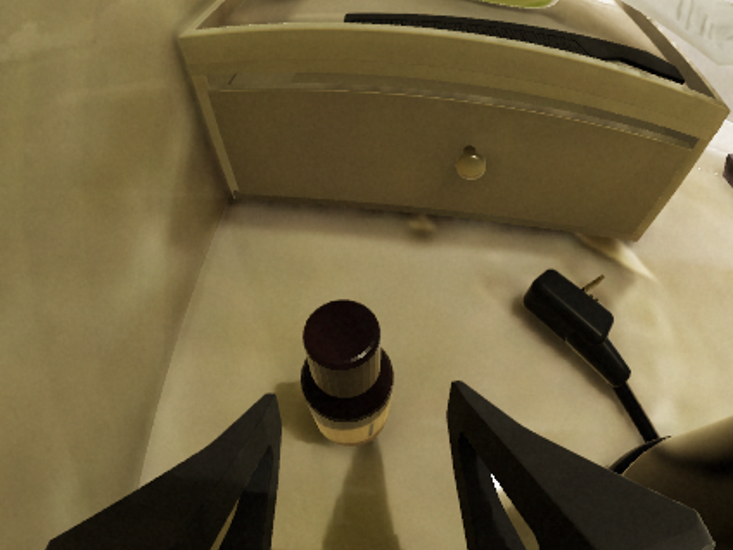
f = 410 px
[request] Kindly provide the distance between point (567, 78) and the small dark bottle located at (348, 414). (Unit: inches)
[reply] 6.1 inches
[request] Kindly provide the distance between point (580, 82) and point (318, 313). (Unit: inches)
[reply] 5.5 inches
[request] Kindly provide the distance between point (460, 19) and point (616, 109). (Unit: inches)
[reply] 3.2 inches
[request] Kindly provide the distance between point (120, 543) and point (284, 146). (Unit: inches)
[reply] 7.2 inches
